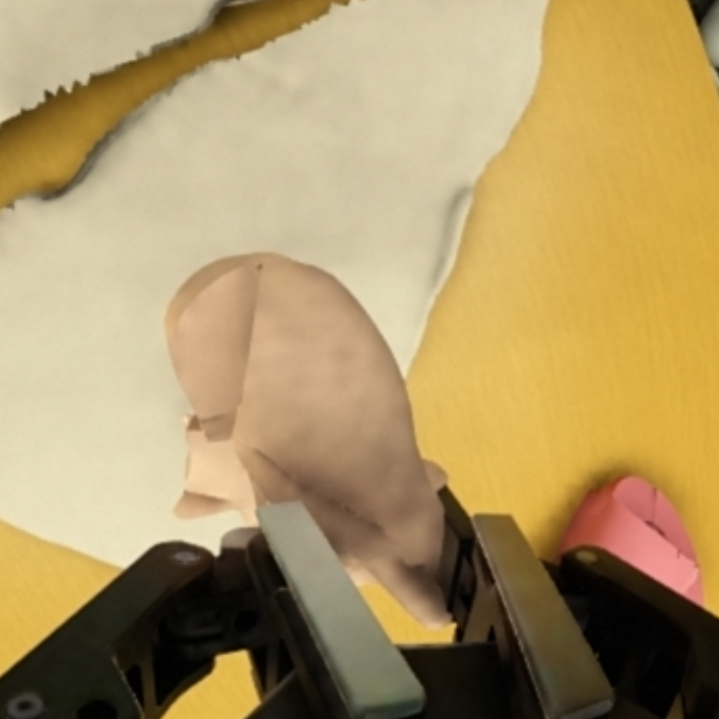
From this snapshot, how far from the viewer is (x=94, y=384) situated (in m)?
0.280

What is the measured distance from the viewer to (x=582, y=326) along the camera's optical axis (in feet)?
1.050

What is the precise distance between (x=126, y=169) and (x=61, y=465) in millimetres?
148

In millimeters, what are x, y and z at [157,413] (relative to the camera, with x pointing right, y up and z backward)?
(-96, -25, -289)

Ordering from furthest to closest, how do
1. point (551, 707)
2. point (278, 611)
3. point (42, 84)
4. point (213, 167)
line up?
point (213, 167) → point (42, 84) → point (278, 611) → point (551, 707)

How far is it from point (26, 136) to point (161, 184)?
6.9 cm

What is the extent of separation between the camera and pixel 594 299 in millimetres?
317

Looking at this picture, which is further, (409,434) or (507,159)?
(507,159)

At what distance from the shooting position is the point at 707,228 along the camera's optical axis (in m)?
0.319

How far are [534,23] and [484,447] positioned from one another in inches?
8.50

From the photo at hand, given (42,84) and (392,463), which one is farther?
(42,84)

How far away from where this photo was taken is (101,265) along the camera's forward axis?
0.268m

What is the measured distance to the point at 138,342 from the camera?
28.0 centimetres

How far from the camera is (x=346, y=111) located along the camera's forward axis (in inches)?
10.59

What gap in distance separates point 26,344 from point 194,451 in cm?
15.6

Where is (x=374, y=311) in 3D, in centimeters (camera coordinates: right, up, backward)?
(0.7, 2.2, -29.6)

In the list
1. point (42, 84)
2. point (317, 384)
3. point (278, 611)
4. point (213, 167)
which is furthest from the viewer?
point (213, 167)

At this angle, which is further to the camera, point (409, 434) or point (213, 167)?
point (213, 167)

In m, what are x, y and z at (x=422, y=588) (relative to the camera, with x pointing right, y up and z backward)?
(0.015, -0.051, -0.137)

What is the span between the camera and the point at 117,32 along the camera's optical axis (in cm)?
22.7

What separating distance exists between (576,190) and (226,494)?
0.230 meters

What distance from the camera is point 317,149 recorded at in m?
0.273
